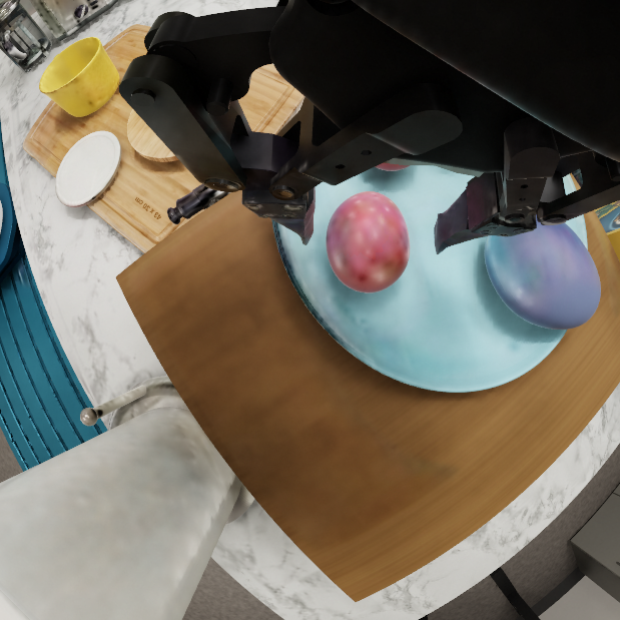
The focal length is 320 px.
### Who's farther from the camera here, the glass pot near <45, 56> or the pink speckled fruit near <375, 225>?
the glass pot

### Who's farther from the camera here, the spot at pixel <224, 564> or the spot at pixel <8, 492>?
the spot at pixel <224, 564>

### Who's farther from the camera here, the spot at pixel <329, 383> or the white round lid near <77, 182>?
the white round lid near <77, 182>

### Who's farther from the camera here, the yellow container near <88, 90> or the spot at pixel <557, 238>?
the yellow container near <88, 90>

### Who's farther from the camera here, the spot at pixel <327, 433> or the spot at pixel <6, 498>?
the spot at pixel <327, 433>

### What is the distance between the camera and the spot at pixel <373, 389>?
roughly 20.9 centimeters

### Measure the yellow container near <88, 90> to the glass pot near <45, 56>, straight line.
roughly 37.1 centimeters

